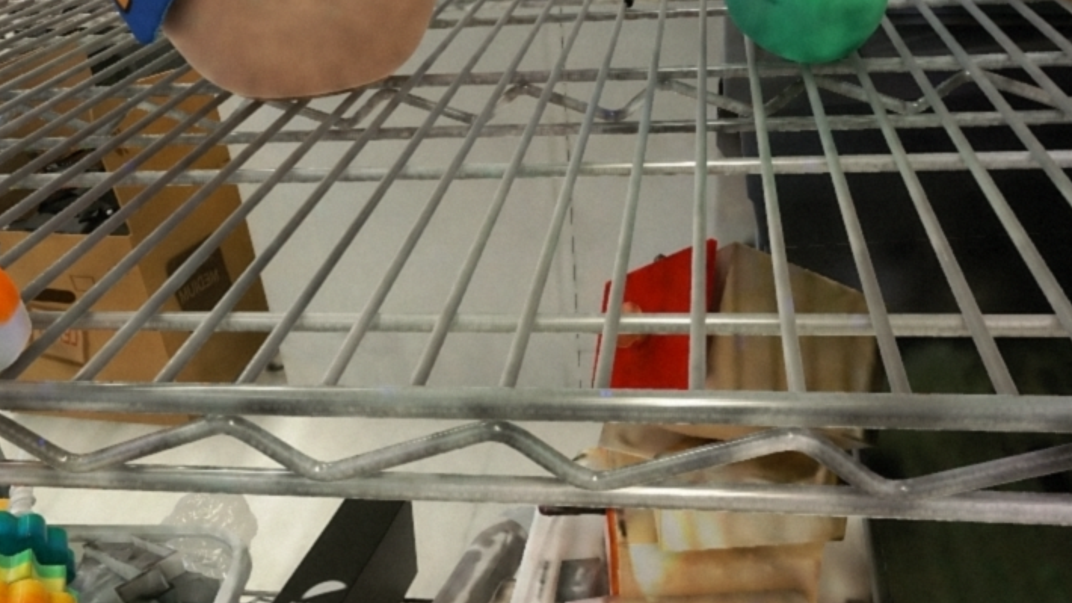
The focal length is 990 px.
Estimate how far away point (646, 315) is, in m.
0.24
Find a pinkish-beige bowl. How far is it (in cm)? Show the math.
Pixel: (289, 30)
Opposite edges: (170, 41), (431, 14)
Apparent size = √((431 − 170)² + (41 − 14)²) = 262 px
Physical size ≈ 10.2 cm
Distance from the camera = focal length × physical size / apparent size = 990 × 10.2 / 262 = 38.5 cm
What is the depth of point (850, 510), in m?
0.20
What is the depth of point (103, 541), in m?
0.92
